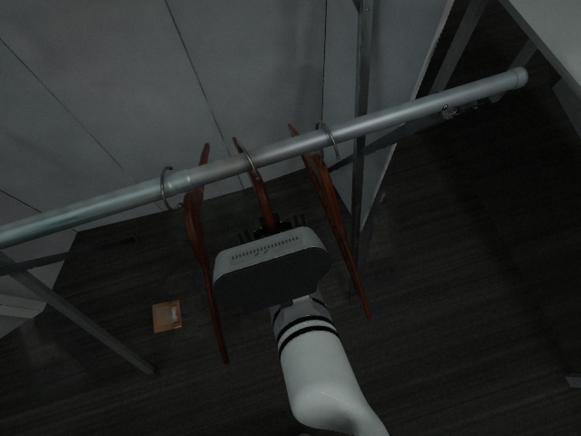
Q: Next: point (x=291, y=360) or point (x=479, y=139), which is closer to the camera? Tell me briefly.
A: Point (x=291, y=360) is closer to the camera.
Q: The metal clothes rack at (x=450, y=102): less than 40 inches from camera? Reply YES or NO.
A: YES
Q: Depth reading at the brown wooden hanger at (x=270, y=227)? Tell me briefly.
A: Somewhere near 19.4 inches.
Q: Estimate how far from the lens point (x=390, y=316) is. Tell me briefly.
A: Depth: 59.4 inches.
Q: How far is point (x=396, y=130) beyond point (x=329, y=423) as seen from the camera? Tell me briefly.
A: About 16.7 inches.
Q: How far from the metal clothes rack at (x=450, y=102) is the brown wooden hanger at (x=270, y=227)? Tell me briefly.
A: The distance is about 11.0 inches.
